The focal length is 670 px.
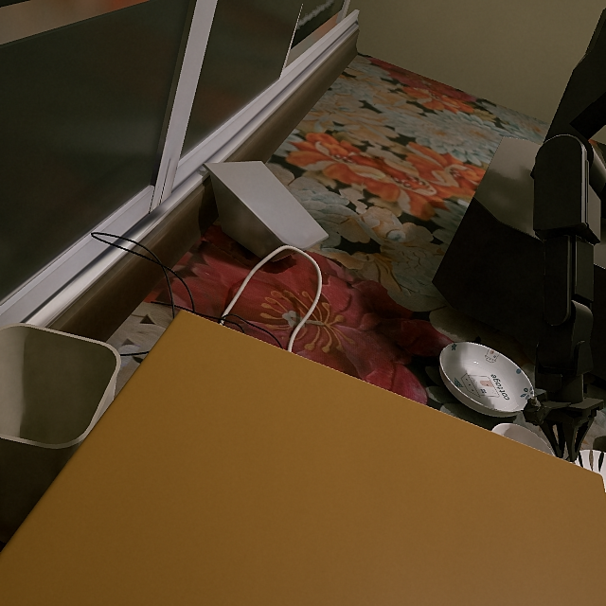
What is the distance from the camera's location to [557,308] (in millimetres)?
1066

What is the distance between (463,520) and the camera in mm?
494

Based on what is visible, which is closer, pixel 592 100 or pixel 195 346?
pixel 195 346

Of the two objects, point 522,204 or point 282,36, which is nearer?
point 522,204

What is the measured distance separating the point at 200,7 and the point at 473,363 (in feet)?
2.594

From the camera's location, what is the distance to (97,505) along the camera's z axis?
41.6cm

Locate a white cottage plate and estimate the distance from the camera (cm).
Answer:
(472, 377), 124.8 cm

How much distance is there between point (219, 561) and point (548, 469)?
30.5cm

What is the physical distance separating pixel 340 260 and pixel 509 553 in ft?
3.366

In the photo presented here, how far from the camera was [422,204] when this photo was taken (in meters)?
1.844

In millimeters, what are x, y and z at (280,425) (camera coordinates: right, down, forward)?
(-17, 95, 516)

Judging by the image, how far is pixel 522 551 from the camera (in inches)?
19.13

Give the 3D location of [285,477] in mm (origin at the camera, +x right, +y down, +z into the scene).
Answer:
(-13, 125, 477)

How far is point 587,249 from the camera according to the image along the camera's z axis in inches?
43.34

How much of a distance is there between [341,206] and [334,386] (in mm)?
1160

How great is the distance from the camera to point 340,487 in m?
0.485

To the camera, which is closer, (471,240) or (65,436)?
(65,436)

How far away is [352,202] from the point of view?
1.727 m
